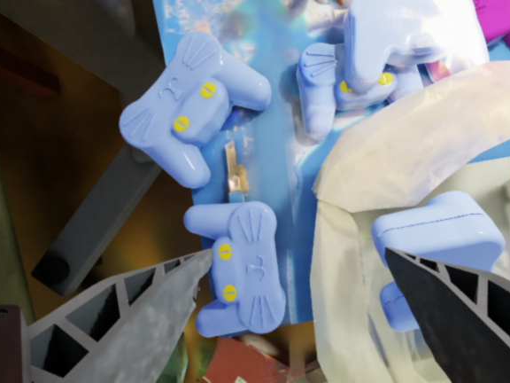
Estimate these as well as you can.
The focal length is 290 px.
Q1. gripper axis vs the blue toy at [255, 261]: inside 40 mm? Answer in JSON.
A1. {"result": false}

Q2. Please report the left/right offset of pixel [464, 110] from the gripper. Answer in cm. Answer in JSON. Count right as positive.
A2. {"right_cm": 12.7}

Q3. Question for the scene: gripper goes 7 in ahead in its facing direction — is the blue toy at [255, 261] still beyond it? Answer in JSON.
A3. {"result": false}

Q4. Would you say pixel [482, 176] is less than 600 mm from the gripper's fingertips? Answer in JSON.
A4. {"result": true}

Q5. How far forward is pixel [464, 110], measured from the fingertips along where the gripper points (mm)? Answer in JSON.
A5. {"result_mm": 127}

